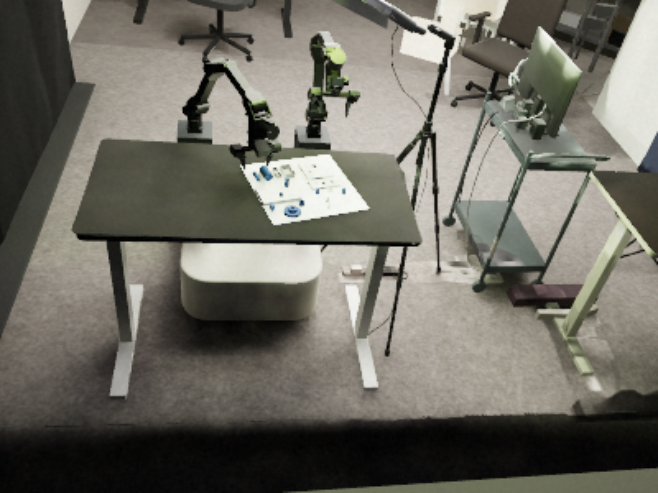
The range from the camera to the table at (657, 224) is 2.53 m.
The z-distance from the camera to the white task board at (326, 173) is 2.44 m.
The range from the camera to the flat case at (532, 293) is 3.28 m.
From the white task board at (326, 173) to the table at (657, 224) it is 1.42 m.
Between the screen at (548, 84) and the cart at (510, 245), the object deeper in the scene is the cart.
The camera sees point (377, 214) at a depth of 2.30 m.
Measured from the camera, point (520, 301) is 3.24 m away.
